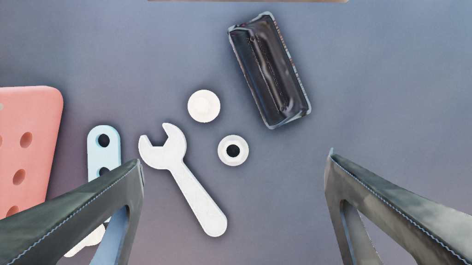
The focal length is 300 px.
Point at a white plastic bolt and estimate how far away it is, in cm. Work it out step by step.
Position in the image: (207, 101)
Opposite edges: (187, 106), (220, 106)
Size in the image = 220 - 187 = 33 px
Real size ≈ 3.3 cm
Depth = focal length · real size / size in the image = 300 · 3.3 / 33 = 30.0 cm
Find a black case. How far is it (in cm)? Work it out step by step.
Position in the image: (268, 81)
Opposite edges: (248, 21), (290, 120)
Size in the image = √((290 - 248)² + (120 - 21)²) = 108 px
Real size ≈ 10.8 cm
Depth = focal length · real size / size in the image = 300 · 10.8 / 108 = 30.0 cm
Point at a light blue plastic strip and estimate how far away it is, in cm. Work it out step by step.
Position in the image: (100, 158)
Opposite edges: (87, 153), (120, 152)
Size in the image = √((120 - 87)² + (153 - 152)²) = 33 px
Real size ≈ 3.3 cm
Depth = focal length · real size / size in the image = 300 · 3.3 / 33 = 30.0 cm
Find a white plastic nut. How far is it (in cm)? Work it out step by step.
Position in the image: (224, 158)
Opposite edges: (222, 139), (244, 161)
Size in the image = √((244 - 222)² + (161 - 139)²) = 31 px
Real size ≈ 3.3 cm
Depth = focal length · real size / size in the image = 300 · 3.3 / 31 = 31.9 cm
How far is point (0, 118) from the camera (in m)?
0.234
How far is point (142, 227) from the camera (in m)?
0.318
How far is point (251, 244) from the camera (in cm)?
31.7
